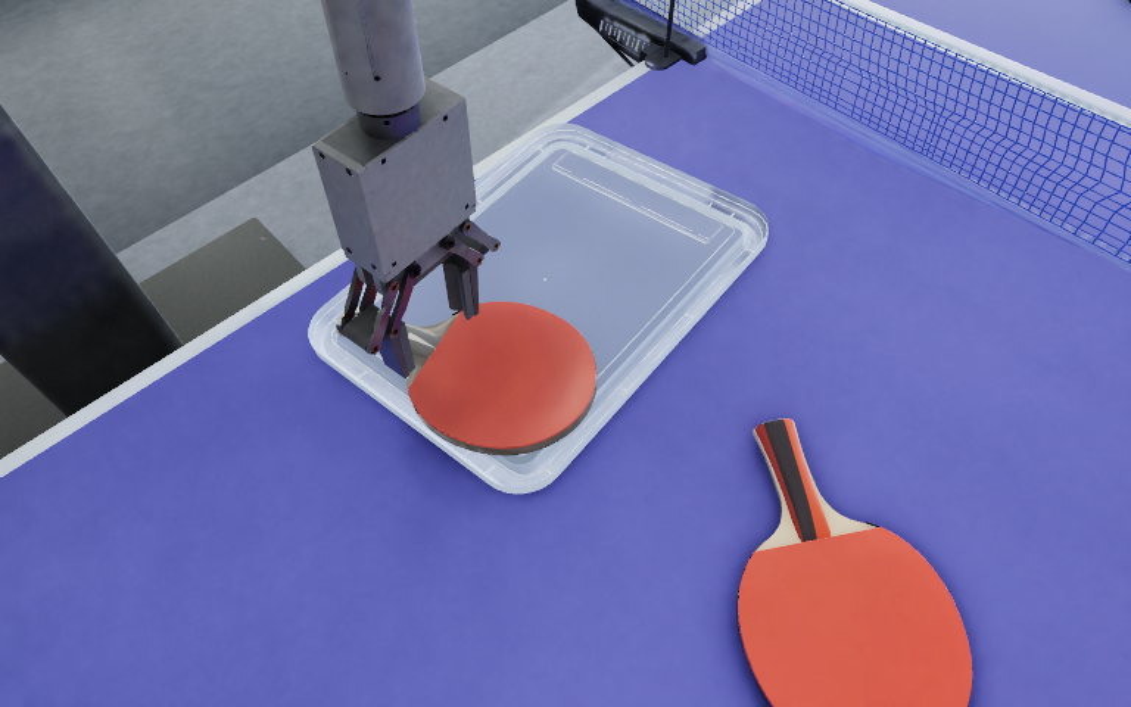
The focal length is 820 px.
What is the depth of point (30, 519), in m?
0.703
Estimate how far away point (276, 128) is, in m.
2.244
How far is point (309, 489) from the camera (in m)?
0.696
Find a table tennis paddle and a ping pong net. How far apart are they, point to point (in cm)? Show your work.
Table tennis paddle: at (900, 647), depth ≈ 56.4 cm
Ping pong net: at (661, 33), depth ≈ 102.7 cm
Gap across the image ≈ 61.4 cm
Depth gap = 102.7 − 56.4 = 46.3 cm
Distance = √(gap across the image² + depth gap²) = √(61.4² + 46.3²) = 76.9 cm
